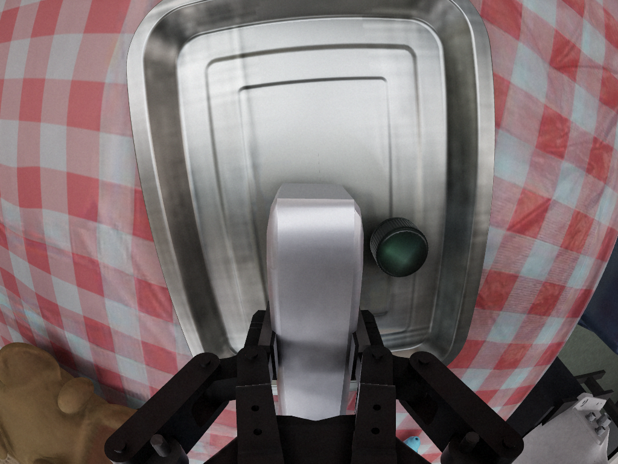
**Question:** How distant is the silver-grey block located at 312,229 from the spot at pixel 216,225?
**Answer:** around 0.076 meters

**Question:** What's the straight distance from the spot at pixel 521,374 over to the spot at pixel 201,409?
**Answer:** around 0.288 meters

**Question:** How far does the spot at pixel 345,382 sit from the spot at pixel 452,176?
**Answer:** around 0.122 meters

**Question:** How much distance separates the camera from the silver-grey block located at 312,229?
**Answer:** around 0.107 meters

